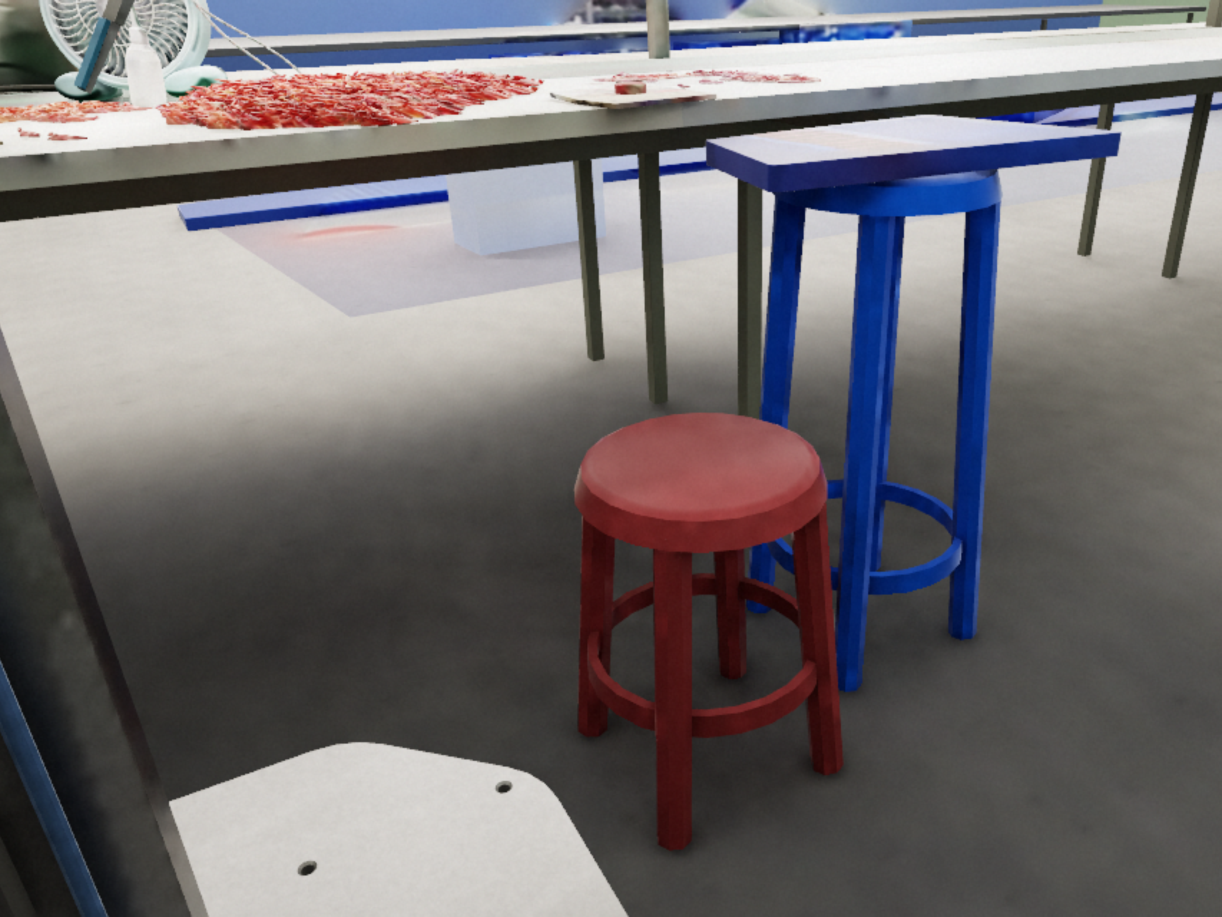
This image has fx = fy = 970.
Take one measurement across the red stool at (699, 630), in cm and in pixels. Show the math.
Actual size: about 33.4 cm
Endpoints: (580, 638), (833, 622)
Apparent size = sqrt((833 - 580)^2 + (638 - 622)^2) = 254 px
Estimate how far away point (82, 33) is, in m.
1.390
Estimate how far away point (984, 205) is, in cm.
118.8
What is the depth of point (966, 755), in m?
1.310
